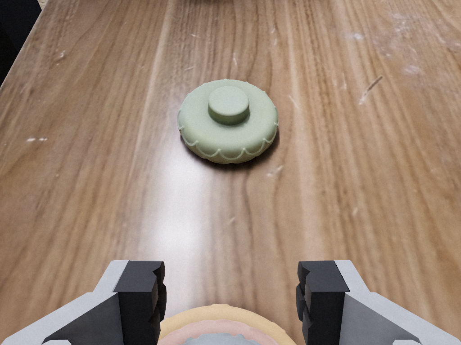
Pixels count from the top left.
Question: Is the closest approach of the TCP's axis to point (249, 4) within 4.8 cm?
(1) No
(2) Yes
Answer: (1)

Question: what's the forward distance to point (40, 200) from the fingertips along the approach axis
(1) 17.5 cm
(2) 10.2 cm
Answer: (2)

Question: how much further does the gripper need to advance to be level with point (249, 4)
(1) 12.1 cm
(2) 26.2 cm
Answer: (2)

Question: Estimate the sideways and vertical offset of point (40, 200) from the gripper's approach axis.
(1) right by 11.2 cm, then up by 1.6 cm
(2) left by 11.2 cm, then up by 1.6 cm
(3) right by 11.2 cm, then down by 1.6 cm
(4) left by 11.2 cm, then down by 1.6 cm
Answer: (4)

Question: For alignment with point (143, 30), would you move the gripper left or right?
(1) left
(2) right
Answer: (1)

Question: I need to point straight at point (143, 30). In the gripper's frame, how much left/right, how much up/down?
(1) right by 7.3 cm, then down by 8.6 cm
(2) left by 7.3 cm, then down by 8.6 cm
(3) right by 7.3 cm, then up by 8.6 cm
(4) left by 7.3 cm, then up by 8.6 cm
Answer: (4)

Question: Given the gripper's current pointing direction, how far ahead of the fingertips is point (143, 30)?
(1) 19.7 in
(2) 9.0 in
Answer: (2)

